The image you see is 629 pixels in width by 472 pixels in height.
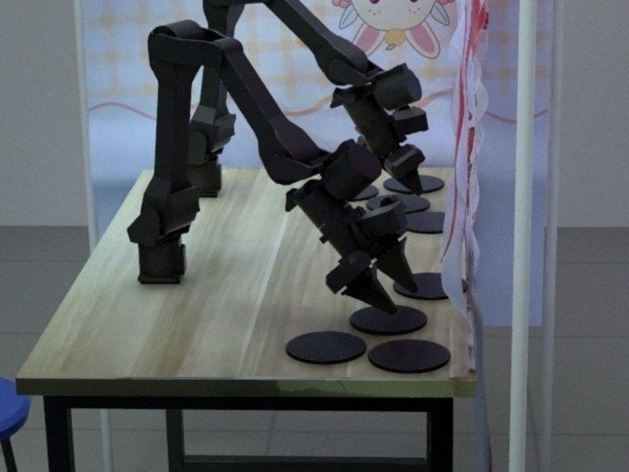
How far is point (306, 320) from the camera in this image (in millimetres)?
2256

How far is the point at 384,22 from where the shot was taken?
294.6cm

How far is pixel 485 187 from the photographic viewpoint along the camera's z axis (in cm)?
302.2

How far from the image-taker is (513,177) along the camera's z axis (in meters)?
3.01

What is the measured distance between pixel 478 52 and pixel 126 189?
0.72 metres

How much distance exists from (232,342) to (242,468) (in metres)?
1.04

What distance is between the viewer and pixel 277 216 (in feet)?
8.97

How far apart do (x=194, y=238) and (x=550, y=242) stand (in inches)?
31.03

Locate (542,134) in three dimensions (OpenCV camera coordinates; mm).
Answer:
(428, -191, 2990)

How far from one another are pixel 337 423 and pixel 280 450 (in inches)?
7.46

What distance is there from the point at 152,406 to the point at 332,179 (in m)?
0.39

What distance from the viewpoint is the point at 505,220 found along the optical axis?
306.5 cm

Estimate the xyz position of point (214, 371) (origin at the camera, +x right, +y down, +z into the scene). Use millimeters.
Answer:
(-132, 177, 2089)

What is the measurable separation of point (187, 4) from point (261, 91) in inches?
30.65

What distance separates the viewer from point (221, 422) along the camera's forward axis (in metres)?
3.70

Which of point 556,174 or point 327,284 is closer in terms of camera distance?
point 327,284

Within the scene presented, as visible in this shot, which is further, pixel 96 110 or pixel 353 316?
pixel 96 110

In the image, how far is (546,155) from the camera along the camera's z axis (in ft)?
9.84

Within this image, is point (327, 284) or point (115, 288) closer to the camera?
point (327, 284)

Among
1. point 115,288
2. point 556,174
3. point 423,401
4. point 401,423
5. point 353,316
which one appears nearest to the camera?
point 423,401

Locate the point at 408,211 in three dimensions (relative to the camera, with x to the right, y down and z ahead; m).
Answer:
(0.161, -0.042, 2.725)

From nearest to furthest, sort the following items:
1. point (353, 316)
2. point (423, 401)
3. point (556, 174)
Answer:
point (423, 401) → point (353, 316) → point (556, 174)

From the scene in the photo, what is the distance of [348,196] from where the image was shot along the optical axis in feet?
7.14
